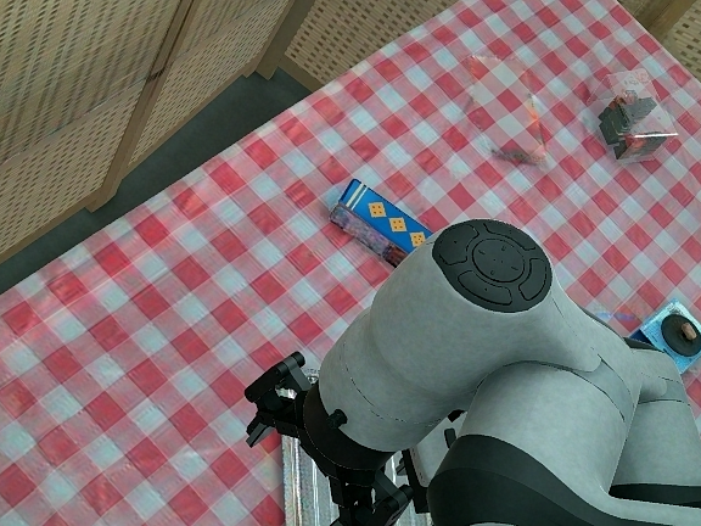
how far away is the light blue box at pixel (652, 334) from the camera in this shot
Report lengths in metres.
1.65m.
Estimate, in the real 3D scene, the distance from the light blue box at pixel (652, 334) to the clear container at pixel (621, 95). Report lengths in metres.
0.35m.
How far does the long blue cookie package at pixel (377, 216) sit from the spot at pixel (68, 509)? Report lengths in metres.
0.50m.
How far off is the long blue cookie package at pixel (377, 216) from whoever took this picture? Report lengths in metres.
1.55m.
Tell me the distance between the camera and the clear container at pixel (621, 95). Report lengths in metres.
1.81m.
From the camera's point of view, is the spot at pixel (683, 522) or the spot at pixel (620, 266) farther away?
The spot at pixel (620, 266).
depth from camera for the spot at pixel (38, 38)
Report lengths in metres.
1.63m.
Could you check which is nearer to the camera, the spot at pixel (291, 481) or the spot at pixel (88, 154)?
The spot at pixel (291, 481).
